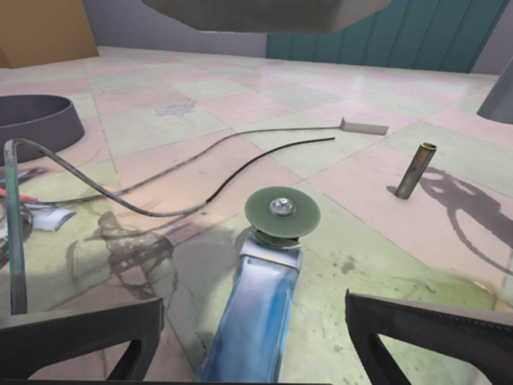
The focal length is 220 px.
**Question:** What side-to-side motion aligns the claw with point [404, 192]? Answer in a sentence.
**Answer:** Measured sideways from the fingers, the position of point [404, 192] is 10.1 inches right.

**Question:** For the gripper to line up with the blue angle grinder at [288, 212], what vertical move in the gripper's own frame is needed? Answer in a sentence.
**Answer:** In the gripper frame, the vertical correction needed to align with the blue angle grinder at [288, 212] is 1.1 inches up.

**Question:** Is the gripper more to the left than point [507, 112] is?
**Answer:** Yes.

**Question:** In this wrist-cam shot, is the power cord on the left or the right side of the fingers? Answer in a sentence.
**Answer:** In the photo, the power cord is found to the left of the gripper.

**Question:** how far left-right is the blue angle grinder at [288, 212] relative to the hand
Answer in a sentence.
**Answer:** Centering the tool tip on the blue angle grinder at [288, 212] calls for a sideways translation of 1.3 inches right.

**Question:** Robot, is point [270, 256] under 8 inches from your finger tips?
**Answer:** Yes.

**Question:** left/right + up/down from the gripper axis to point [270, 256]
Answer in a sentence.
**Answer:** The in-plane displacement from the gripper axis to point [270, 256] amounts to 0.5 inches right and 0.5 inches down.

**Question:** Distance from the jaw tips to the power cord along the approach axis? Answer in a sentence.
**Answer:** Counting only the direction the gripper points, the power cord is ahead of the jaw tips by 0.8 inches.

